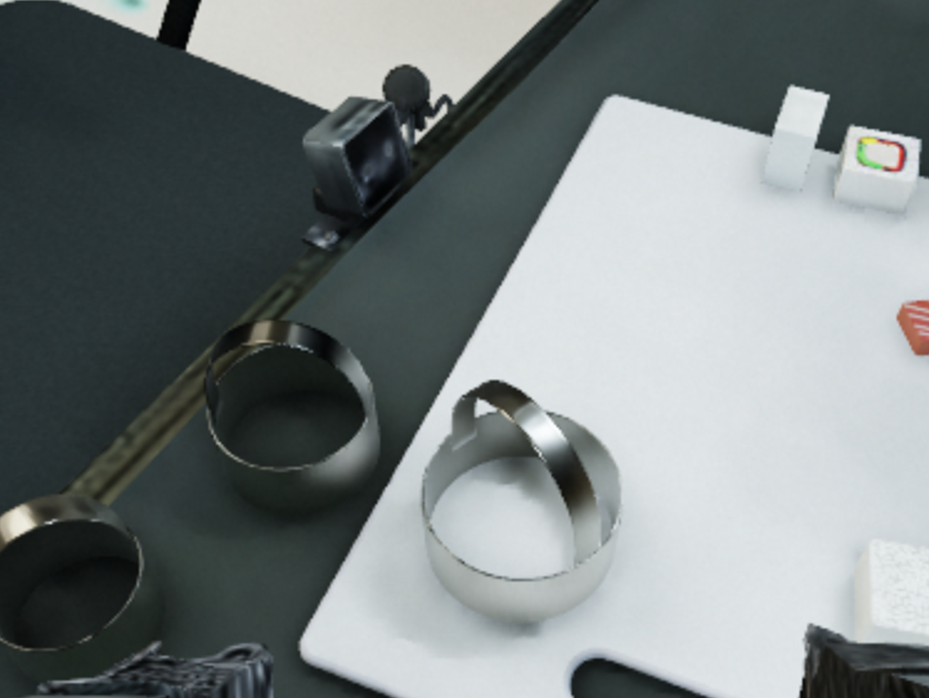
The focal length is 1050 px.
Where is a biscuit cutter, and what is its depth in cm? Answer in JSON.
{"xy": [326, 488], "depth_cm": 41.5}
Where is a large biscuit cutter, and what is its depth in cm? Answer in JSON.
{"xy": [465, 445], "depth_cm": 41.6}
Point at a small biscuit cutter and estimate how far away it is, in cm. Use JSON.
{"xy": [16, 552], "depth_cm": 38.1}
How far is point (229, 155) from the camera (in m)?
0.81
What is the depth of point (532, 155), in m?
0.57
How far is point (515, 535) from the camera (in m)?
0.41
